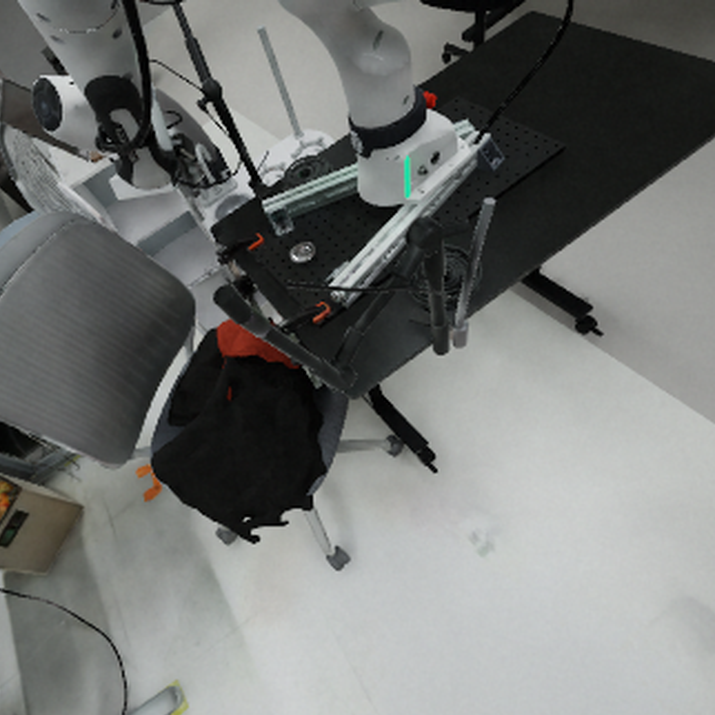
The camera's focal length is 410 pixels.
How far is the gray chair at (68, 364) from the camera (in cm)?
83.9
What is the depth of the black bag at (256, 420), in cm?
82.0
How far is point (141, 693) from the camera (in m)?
1.315
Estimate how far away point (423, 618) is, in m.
1.205
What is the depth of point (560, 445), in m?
1.312
